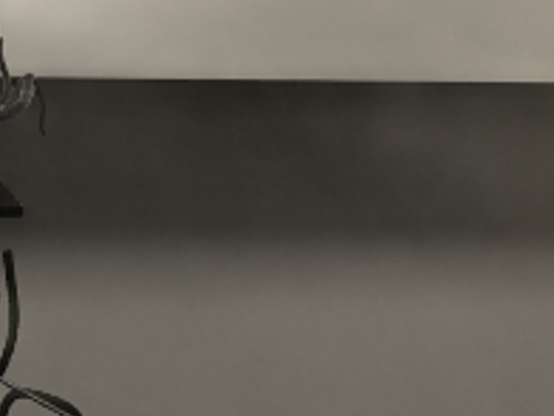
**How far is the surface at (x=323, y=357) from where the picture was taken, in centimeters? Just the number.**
301

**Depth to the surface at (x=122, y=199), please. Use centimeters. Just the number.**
292

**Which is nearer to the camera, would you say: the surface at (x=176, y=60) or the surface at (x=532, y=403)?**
surface at (x=176, y=60)

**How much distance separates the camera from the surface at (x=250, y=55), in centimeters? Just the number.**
266

